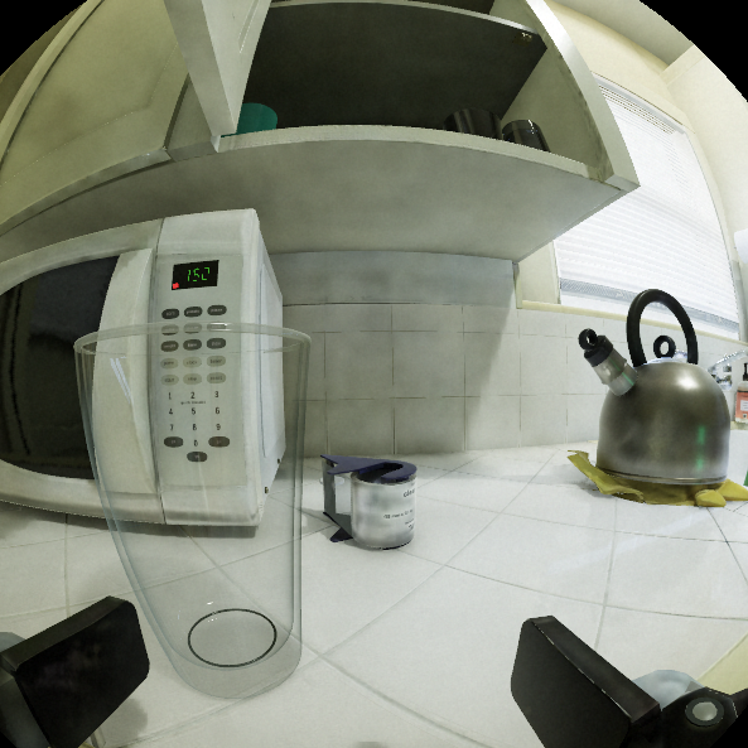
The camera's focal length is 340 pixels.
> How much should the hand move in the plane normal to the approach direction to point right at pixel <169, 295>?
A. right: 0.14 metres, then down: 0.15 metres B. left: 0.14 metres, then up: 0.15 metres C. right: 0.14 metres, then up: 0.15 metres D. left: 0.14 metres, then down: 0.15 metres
B. left: 0.14 metres, then up: 0.15 metres
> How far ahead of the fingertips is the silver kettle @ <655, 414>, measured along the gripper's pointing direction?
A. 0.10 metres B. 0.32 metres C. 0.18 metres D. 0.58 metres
C. 0.18 metres
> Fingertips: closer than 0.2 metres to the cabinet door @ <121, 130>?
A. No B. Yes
A. No
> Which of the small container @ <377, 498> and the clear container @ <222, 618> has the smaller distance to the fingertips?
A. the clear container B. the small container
A. the clear container
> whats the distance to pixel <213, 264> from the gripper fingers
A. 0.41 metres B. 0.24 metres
B. 0.24 metres
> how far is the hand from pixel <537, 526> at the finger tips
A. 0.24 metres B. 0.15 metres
A. 0.24 metres
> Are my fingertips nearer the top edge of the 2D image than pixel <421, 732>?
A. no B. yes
B. yes
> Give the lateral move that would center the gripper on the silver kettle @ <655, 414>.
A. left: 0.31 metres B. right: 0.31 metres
B. right: 0.31 metres
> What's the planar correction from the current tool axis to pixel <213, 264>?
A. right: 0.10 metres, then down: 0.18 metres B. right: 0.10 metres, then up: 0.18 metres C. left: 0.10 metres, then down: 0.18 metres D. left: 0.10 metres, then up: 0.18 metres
D. left: 0.10 metres, then up: 0.18 metres
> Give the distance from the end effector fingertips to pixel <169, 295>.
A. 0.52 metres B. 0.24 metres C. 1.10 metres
B. 0.24 metres
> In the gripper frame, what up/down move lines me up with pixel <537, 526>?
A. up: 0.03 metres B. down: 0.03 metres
B. down: 0.03 metres
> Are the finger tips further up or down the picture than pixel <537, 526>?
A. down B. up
A. down
